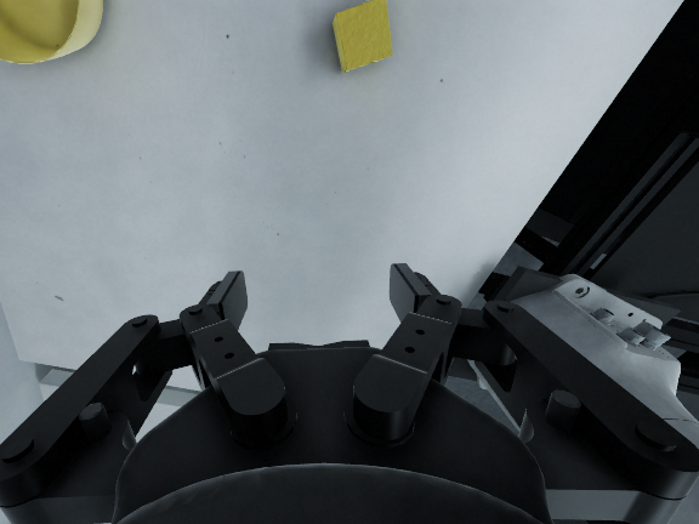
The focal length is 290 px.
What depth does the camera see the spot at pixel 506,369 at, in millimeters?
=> around 110 mm
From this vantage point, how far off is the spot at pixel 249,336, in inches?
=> around 15.2 in
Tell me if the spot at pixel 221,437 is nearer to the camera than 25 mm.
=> no
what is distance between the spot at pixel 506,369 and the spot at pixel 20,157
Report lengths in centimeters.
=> around 42.1 cm
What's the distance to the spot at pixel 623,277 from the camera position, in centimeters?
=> around 43.9 cm
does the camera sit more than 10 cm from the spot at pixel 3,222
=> yes
